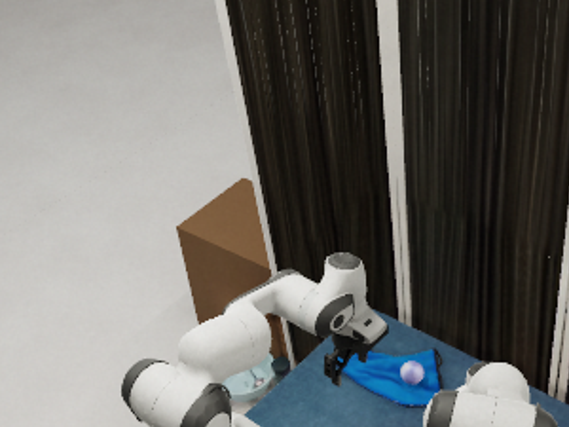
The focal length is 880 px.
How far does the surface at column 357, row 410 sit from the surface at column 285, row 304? Close to 0.64 m.
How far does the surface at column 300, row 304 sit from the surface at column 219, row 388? Close to 0.33 m.
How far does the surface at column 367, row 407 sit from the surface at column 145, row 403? Close to 0.94 m.
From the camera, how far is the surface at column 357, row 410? The surface at column 357, row 410 sits about 2.30 m away.
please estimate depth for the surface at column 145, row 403 Looks like 1.51 m.
